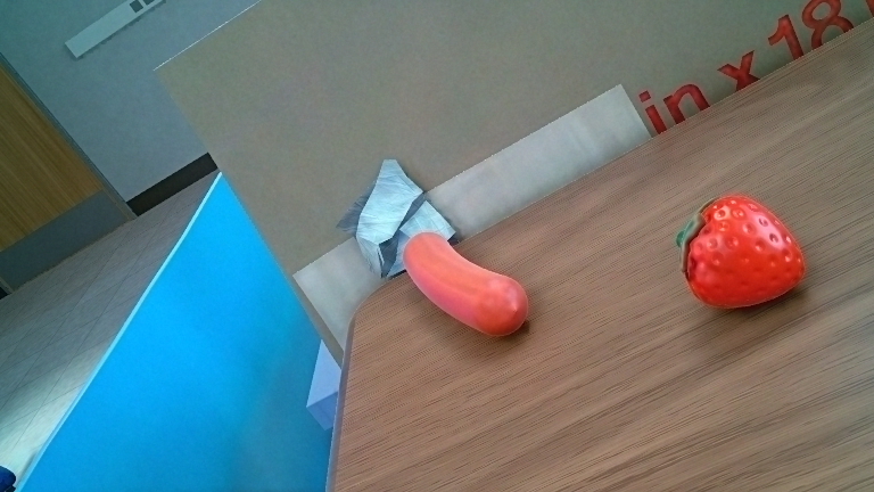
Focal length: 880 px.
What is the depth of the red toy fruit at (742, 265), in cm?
29.8
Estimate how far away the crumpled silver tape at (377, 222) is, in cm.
50.9
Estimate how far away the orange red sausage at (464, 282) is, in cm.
40.9
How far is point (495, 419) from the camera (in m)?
0.338
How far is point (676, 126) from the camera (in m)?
0.455
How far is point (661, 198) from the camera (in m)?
0.404
